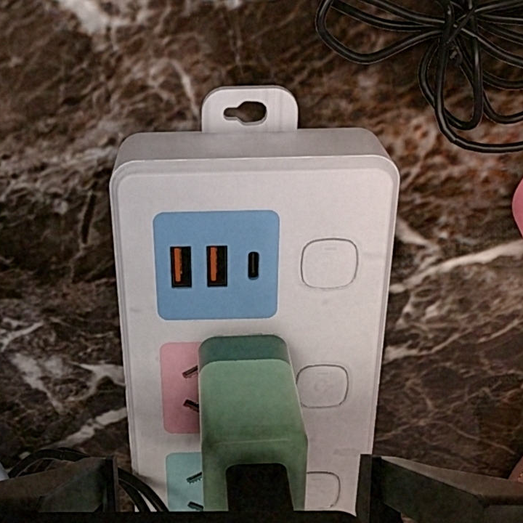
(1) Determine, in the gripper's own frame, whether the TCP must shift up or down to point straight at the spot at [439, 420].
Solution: down
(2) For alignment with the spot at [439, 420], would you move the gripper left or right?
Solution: right
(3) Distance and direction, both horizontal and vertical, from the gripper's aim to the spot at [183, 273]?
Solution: 1.4cm to the left / 4.4cm up
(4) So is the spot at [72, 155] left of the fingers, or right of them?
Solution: left
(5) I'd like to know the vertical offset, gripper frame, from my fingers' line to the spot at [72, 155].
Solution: 7.7cm up
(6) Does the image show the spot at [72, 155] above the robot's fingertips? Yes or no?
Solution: yes
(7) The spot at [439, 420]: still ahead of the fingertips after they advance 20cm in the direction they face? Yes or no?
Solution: no
